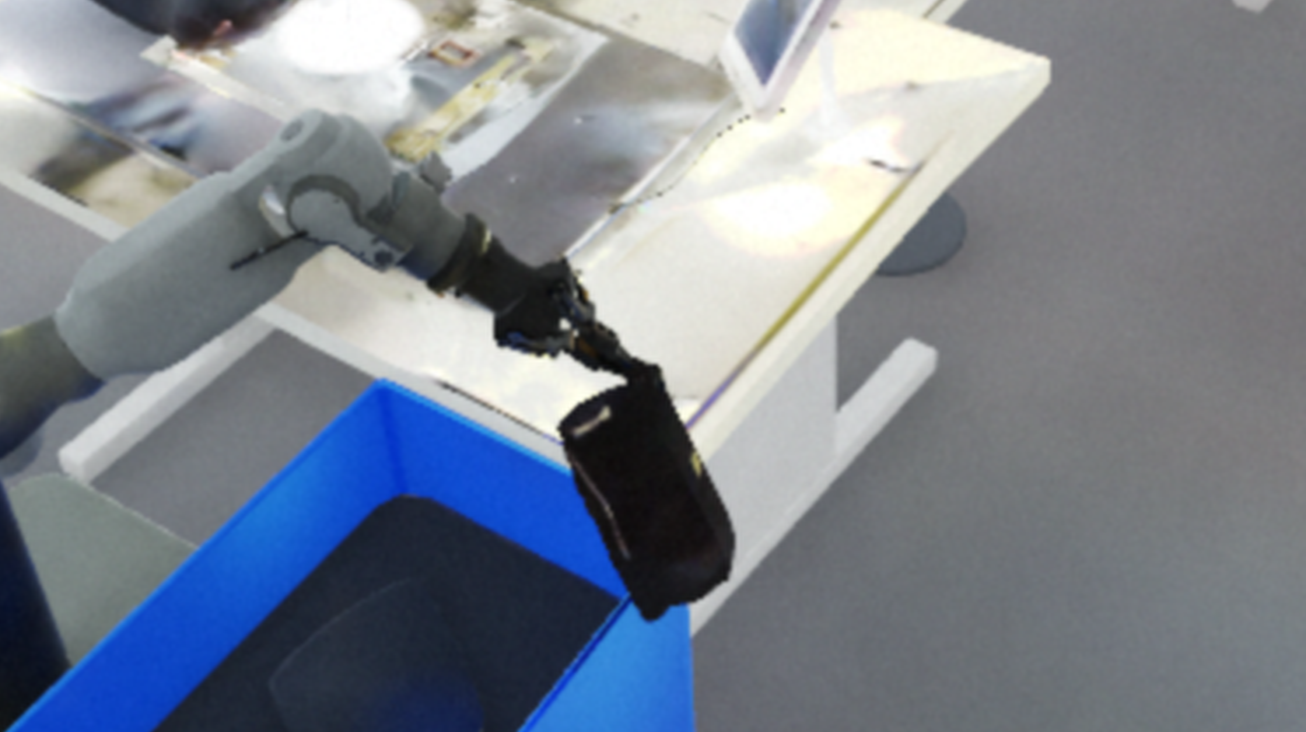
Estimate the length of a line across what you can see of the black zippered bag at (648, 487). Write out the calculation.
Actual size ≈ 11.5 cm
Edges: (592, 514), (703, 462)
Apparent size = sqrt((703 - 592)^2 + (514 - 462)^2) = 123 px
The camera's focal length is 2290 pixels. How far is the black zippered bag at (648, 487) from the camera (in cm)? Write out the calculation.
Distance = focal length * actual size / apparent size = 2290 * 11.5 / 123 = 214.1 cm
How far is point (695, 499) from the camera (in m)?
2.068
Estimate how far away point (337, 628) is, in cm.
231.0
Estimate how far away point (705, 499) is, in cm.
208.9
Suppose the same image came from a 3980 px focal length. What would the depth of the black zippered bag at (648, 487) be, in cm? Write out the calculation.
Distance = focal length * actual size / apparent size = 3980 * 11.5 / 123 = 372.1 cm
